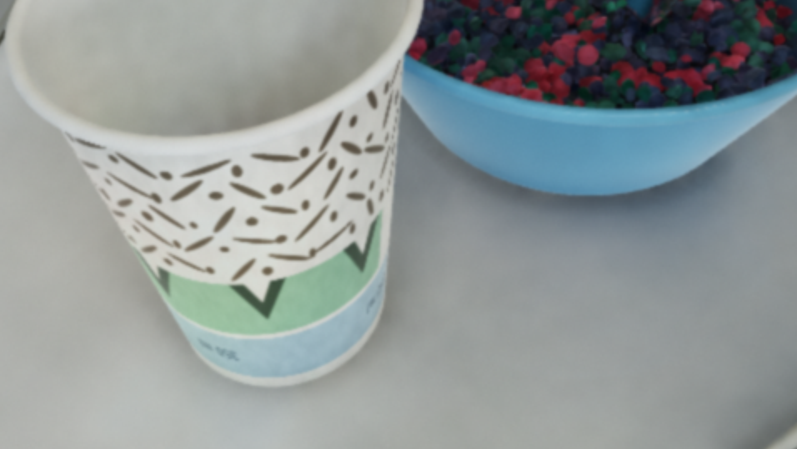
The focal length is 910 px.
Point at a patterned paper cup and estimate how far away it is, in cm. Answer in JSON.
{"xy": [227, 74], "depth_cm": 25.8}
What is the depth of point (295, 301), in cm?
22.1
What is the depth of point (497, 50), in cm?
30.2
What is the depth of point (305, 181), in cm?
18.7
